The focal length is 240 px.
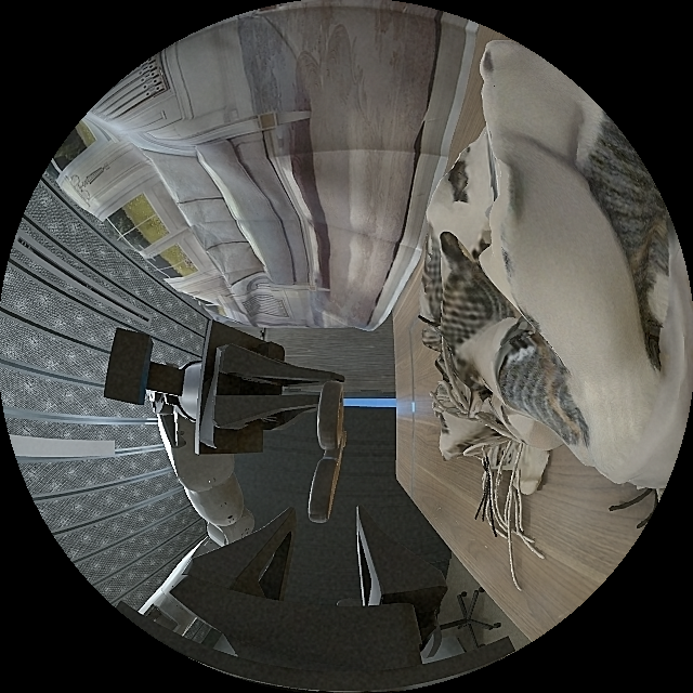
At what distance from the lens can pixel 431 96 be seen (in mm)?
193

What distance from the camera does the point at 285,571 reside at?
3.13 inches

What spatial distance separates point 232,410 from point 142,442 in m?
1.754

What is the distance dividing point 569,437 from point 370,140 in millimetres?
410

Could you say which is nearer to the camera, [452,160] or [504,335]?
[504,335]

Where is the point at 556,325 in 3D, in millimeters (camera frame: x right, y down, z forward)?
(58, -6, 49)

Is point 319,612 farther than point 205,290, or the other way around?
point 205,290

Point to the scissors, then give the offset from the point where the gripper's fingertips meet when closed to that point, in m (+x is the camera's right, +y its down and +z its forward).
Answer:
(332, 435), offset (0.005, -0.051, 0.001)

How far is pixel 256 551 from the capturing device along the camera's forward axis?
6.0cm

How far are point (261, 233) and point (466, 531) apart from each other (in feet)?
2.492

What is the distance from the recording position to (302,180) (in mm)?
330

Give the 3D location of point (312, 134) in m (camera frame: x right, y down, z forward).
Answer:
(-0.050, -0.311, 0.254)

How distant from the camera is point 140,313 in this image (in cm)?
118.1

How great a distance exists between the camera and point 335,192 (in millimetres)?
356

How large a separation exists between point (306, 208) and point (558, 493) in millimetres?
575

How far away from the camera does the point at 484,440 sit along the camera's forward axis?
0.581 ft

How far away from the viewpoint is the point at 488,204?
0.408 feet

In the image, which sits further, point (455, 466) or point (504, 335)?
point (455, 466)
